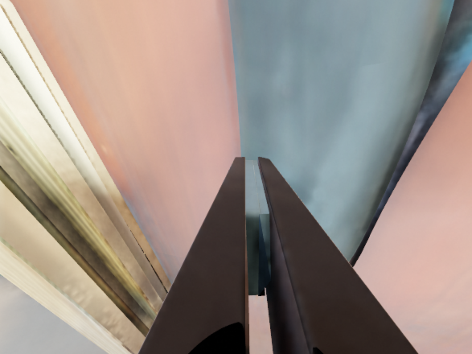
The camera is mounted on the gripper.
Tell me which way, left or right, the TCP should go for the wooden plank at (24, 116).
Left
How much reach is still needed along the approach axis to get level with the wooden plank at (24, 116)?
10 millimetres
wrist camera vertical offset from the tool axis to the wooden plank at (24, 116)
30 millimetres up
